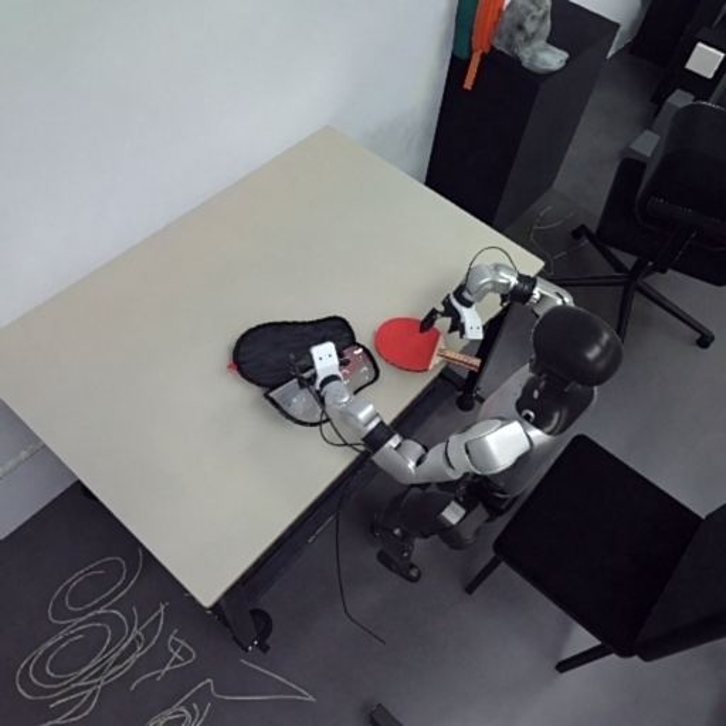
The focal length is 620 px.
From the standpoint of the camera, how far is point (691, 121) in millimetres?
2036

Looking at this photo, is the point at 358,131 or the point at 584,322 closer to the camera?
the point at 584,322

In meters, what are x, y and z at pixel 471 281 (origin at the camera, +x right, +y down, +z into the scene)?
(0.227, -0.171, 1.304)

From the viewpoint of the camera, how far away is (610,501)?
1610 millimetres

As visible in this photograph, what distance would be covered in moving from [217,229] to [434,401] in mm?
1005

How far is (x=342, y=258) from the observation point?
1622mm

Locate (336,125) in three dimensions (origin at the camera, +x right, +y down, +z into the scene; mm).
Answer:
(-83, -753, 1974)

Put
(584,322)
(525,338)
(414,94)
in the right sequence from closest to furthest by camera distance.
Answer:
(584,322) → (414,94) → (525,338)

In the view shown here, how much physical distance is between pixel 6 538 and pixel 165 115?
4.479 feet

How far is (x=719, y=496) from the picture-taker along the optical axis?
218.6 centimetres

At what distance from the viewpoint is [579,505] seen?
1.596 meters

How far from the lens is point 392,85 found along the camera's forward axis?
82.10 inches

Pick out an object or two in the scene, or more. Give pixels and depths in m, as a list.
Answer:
- table tennis paddle (393, 349): 1.456 m
- black seat (599, 504): 1.603 m

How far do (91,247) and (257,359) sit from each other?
49.4 cm

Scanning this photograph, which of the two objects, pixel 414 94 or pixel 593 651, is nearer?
pixel 593 651

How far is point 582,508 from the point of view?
5.224ft

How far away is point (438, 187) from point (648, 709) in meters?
2.040

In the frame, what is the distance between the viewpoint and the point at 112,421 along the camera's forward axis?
4.308 ft
